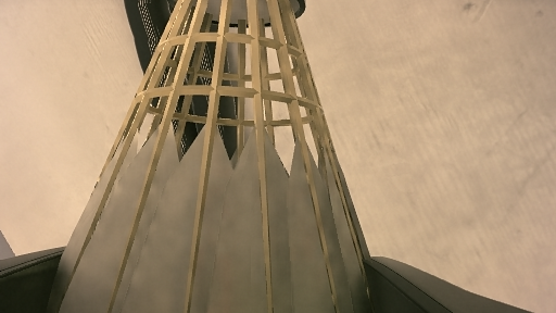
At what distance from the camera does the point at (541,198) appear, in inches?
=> 10.2 inches.
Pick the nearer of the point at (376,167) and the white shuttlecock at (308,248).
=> The white shuttlecock at (308,248).
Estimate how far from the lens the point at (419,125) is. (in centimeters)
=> 27.5 centimeters.
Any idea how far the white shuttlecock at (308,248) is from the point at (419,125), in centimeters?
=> 22.1 centimeters.
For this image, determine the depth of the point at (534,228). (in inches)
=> 10.5 inches.
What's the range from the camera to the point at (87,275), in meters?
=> 0.067 meters.
